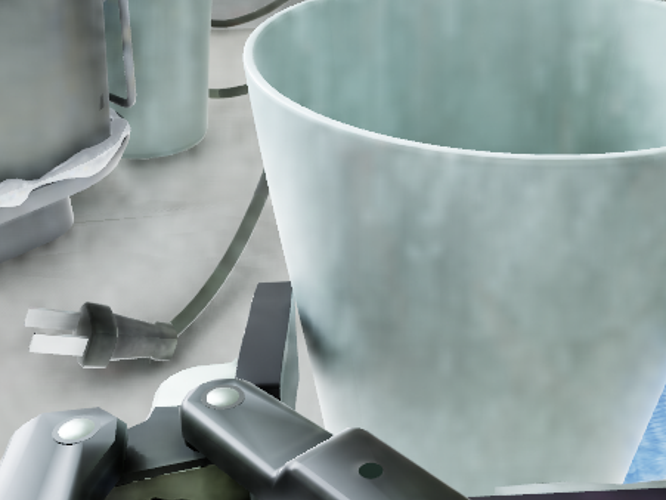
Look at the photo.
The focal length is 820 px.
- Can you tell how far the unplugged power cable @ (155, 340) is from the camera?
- 25.9 cm
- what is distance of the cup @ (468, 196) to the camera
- 10.4 cm
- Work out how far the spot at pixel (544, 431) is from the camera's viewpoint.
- 13.3 cm
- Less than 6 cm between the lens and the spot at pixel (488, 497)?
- no
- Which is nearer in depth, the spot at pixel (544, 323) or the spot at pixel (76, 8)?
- the spot at pixel (544, 323)
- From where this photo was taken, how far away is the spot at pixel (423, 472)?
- 9.1 cm
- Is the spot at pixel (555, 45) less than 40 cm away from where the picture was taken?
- yes
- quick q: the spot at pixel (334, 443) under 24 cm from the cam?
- yes
